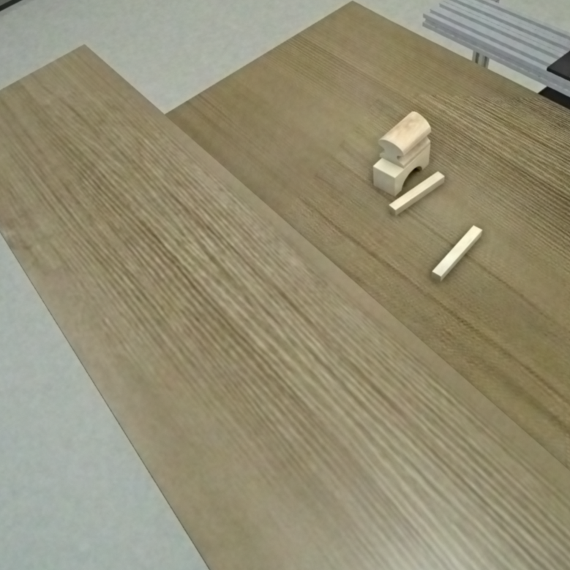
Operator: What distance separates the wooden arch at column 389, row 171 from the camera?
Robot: 579 millimetres.
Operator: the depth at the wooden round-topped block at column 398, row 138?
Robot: 562 millimetres.
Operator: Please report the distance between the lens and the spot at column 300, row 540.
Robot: 302 millimetres.
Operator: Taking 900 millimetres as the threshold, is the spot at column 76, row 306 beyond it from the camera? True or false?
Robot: False.
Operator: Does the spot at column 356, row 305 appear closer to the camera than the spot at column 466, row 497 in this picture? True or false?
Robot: False.
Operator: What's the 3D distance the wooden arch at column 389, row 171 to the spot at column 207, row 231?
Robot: 235 millimetres.
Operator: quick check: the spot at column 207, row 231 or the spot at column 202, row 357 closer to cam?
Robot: The spot at column 202, row 357.
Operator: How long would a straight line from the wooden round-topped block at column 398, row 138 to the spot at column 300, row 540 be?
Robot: 400 millimetres.
